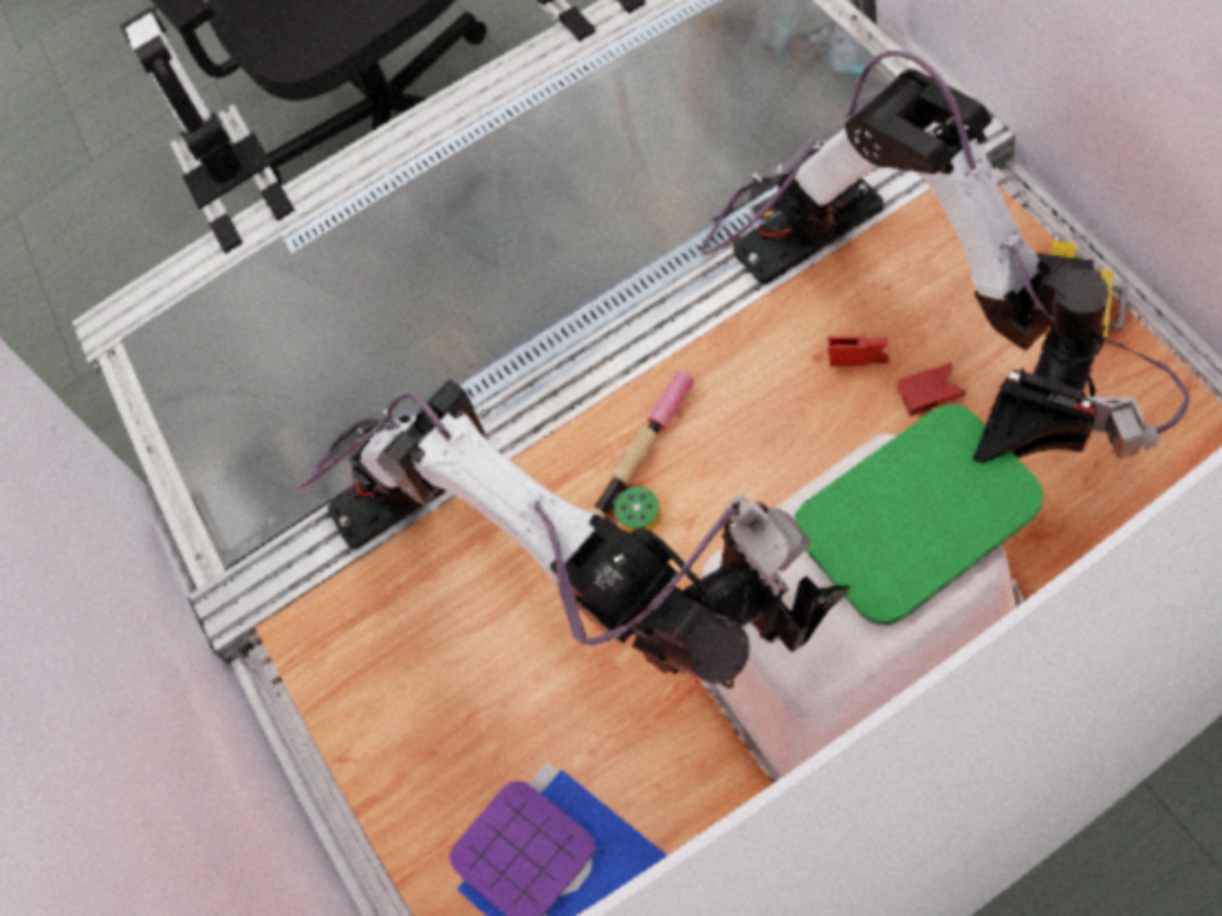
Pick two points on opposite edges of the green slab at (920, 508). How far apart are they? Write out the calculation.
Actual span ≈ 19.8 cm
Edges: (830, 578), (981, 463)
Span in pixels = sqrt((981 - 830)^2 + (578 - 463)^2) = 190 px
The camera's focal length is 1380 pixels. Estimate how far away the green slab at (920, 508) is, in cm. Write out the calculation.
Distance from the camera = focal length * actual span / span in pixels = 1380 * 19.8 / 190 = 143.8 cm
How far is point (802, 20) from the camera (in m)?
1.991
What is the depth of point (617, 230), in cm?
181.9
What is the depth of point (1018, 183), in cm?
187.0
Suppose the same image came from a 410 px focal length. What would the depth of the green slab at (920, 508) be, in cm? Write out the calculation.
Distance from the camera = focal length * actual span / span in pixels = 410 * 19.8 / 190 = 42.7 cm
